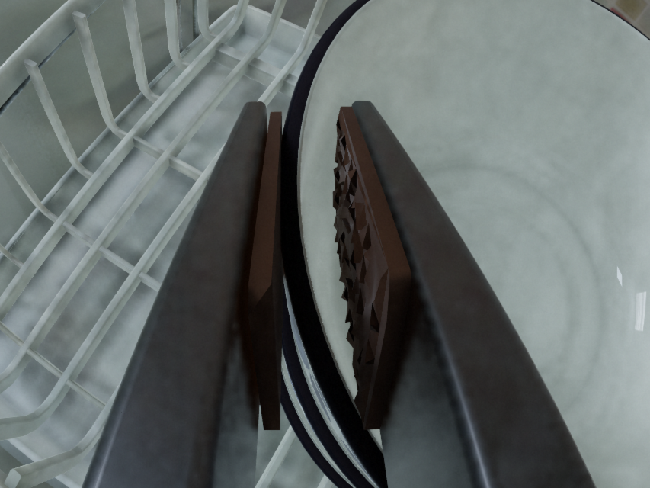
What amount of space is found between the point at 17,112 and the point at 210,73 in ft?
0.49

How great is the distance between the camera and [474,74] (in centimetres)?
13.7

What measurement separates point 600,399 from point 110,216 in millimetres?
249

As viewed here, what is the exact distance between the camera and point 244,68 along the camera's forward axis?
9.92 inches

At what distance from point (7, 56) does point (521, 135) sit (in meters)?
0.37

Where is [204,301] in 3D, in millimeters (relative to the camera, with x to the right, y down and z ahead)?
(-9, 5, 35)

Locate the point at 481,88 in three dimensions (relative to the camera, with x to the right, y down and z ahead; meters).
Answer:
(0.053, -0.050, 0.141)

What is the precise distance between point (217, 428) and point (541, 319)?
14.1 centimetres

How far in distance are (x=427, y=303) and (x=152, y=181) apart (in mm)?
206

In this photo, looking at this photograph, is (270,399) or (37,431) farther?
(37,431)

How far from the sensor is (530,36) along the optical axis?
12.6 centimetres

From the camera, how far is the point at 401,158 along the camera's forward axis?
5.8 cm

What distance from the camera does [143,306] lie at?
0.23 meters

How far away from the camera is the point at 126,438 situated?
2.5 centimetres

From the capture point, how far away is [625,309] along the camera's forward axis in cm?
14.1

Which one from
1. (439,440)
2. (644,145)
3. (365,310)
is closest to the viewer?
(439,440)

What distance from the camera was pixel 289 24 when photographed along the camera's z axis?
30.4 cm

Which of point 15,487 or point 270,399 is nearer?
point 270,399

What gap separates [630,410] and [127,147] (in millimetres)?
248

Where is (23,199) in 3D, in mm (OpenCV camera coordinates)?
(-193, -25, 250)

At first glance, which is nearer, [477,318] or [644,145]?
[477,318]

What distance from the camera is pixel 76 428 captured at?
0.629ft

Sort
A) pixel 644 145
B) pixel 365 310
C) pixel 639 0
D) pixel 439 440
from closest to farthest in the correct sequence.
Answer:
pixel 439 440 → pixel 365 310 → pixel 644 145 → pixel 639 0
